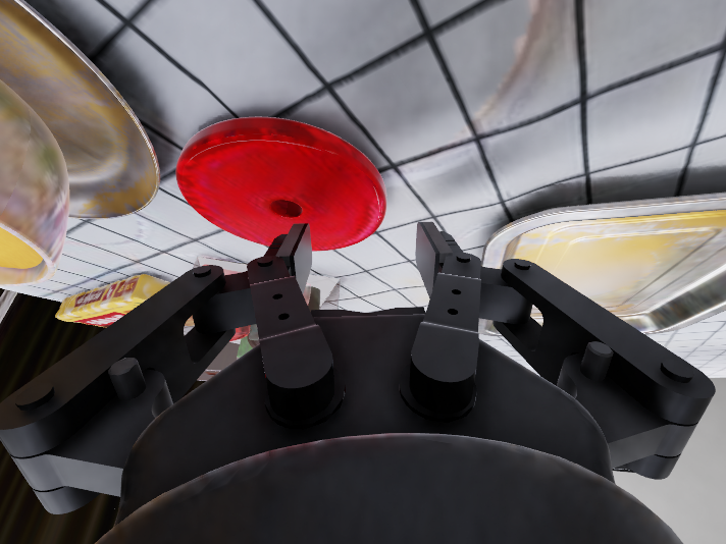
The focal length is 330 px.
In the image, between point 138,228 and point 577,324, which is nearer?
point 577,324

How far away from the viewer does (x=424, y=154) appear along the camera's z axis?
0.14 meters

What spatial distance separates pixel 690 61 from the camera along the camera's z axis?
91 millimetres

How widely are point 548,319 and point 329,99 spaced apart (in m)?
0.10

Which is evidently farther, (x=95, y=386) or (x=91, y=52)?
(x=91, y=52)

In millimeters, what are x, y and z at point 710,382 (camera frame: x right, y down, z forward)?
(69, 21, 64)

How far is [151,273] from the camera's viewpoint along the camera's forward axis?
289 millimetres

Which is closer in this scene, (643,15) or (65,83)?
(643,15)

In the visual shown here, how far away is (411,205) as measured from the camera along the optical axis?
174 mm

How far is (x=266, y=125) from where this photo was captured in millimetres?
118

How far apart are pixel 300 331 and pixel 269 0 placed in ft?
0.30

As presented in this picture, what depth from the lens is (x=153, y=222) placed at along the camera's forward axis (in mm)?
206

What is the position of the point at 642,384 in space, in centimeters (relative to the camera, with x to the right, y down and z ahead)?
(5.8, 2.2, 6.8)

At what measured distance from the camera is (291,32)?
0.09 m

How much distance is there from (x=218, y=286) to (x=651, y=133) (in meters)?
0.17

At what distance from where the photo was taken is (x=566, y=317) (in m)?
0.08

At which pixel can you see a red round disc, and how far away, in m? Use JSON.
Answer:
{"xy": [282, 189], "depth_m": 0.146}

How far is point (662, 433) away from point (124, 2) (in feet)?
0.56
